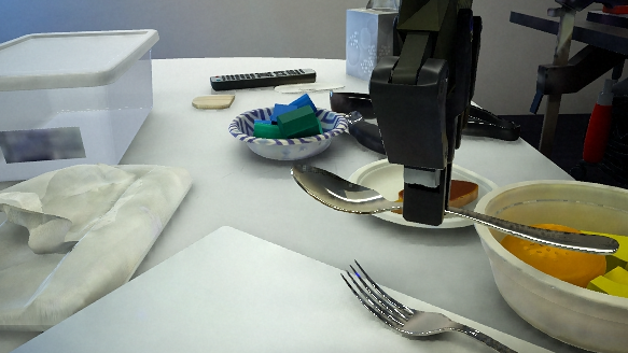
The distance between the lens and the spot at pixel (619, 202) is 35.9cm.
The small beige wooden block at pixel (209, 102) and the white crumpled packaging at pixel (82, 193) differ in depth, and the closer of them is the white crumpled packaging.
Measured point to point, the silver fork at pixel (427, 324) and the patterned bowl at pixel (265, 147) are 32.9cm apart.
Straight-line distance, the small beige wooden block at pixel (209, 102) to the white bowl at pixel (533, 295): 63.2cm.
